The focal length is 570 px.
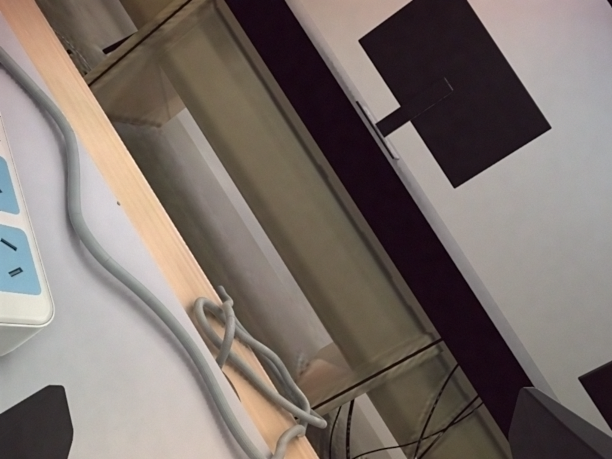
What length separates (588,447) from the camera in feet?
0.279

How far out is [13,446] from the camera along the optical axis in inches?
3.64

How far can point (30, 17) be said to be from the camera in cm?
48.6

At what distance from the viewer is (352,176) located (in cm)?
152.7

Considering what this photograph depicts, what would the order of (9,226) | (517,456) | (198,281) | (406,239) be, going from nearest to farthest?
(517,456) → (9,226) → (198,281) → (406,239)

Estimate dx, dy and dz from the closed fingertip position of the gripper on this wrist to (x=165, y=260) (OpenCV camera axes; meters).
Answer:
(-0.109, -0.012, 0.340)

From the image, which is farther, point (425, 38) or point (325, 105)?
point (425, 38)

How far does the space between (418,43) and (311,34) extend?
319mm

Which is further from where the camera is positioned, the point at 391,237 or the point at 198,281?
the point at 391,237

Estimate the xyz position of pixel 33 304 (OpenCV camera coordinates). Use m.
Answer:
(-0.113, 0.031, 0.235)

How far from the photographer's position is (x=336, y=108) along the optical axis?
4.986 ft

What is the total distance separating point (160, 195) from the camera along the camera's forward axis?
1.998 m

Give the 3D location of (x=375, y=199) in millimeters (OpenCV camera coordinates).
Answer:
(184, -81, 1518)

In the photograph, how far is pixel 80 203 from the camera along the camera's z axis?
0.344m

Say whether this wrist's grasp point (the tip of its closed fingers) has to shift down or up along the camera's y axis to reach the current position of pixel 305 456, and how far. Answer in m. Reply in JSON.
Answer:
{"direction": "down", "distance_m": 0.151}

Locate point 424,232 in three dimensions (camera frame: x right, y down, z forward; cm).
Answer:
(31.2, 0.7, 149.5)

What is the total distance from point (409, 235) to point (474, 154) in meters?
0.370

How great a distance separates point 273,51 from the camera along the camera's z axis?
1547mm

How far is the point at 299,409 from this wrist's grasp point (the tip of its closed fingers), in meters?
0.382

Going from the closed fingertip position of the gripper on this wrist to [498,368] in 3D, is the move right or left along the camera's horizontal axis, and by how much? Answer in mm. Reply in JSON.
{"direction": "right", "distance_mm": 505}

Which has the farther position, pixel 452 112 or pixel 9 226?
pixel 452 112

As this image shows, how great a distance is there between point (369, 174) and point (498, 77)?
1.643ft

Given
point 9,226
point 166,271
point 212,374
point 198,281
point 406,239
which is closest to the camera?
point 9,226

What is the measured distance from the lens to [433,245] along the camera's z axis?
4.896ft

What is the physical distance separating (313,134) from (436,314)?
0.582 metres

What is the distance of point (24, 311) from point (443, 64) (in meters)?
1.621

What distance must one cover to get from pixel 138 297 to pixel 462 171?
147.9 cm
